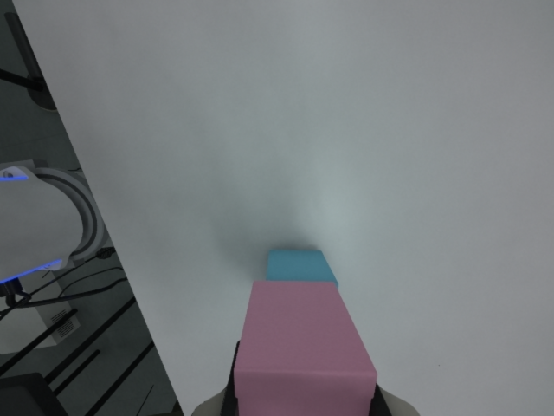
- How far is point (313, 29) located from the chair seat @ (18, 399)?
- Roughly 138.6cm.
- In this picture, how far from the camera is point (245, 261)?
- Roughly 20.6cm from the viewpoint.
- Compare the depth of the chair seat @ (18, 399) and point (204, 392); which is closer to the camera?
- The nearer one is point (204, 392).
